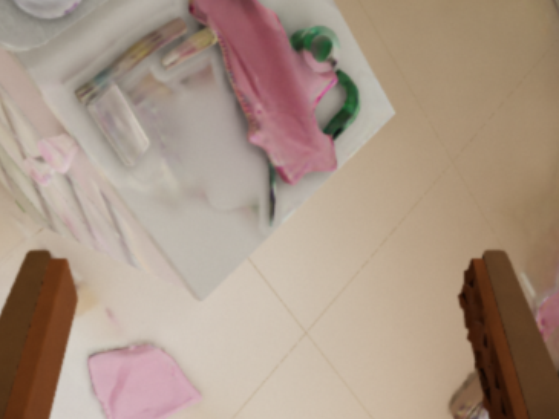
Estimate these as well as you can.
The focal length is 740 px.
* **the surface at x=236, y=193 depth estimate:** 783 mm
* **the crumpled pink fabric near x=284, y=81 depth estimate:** 773 mm
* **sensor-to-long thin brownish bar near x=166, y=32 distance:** 706 mm
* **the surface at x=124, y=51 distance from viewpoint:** 691 mm
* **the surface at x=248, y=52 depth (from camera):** 745 mm
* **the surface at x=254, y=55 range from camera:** 749 mm
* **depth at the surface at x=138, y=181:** 721 mm
